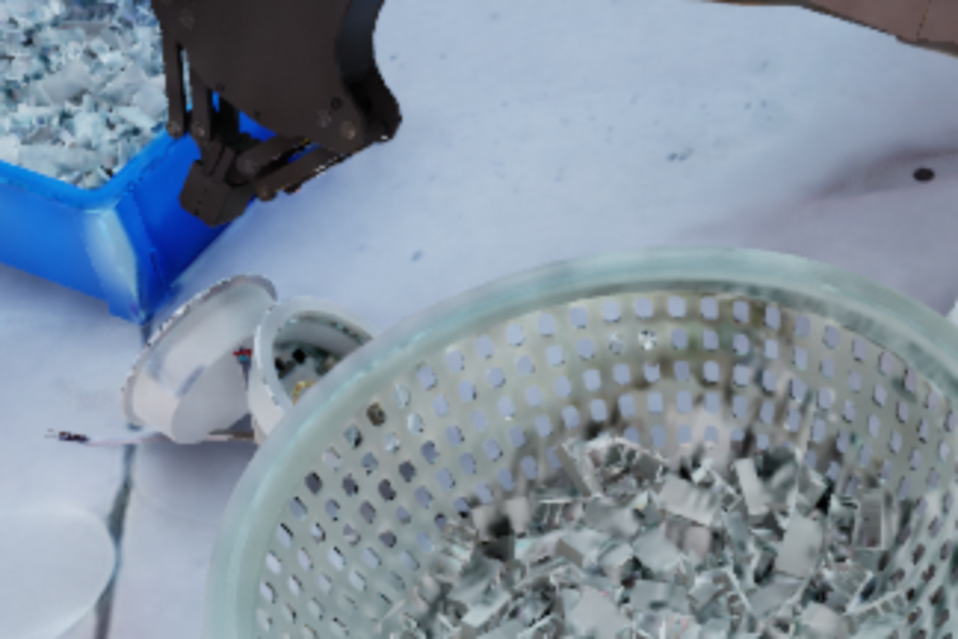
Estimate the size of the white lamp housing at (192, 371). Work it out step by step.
Actual size ≈ 6.0 cm
Edges: (176, 440), (214, 284)
Size in pixels = √((214 − 176)² + (440 − 284)²) = 161 px
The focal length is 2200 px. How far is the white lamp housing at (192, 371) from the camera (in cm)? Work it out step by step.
Depth = focal length × actual size / size in pixels = 2200 × 6.0 / 161 = 82.0 cm
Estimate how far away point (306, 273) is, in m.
0.887
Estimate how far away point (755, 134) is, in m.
0.916
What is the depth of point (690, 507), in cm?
73.5
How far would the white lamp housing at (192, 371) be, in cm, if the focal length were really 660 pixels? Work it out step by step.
Depth = focal length × actual size / size in pixels = 660 × 6.0 / 161 = 24.6 cm
